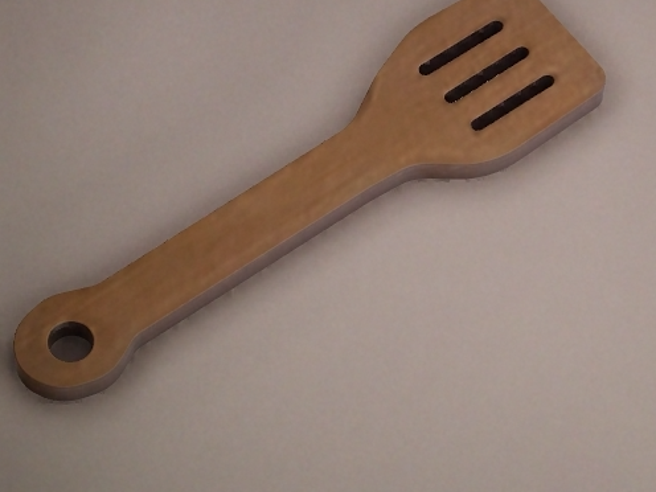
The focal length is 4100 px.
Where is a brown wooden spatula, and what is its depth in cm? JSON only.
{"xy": [397, 142], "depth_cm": 89.8}
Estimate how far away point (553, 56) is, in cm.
91.2
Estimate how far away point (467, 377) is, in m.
0.88
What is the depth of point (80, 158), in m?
0.90
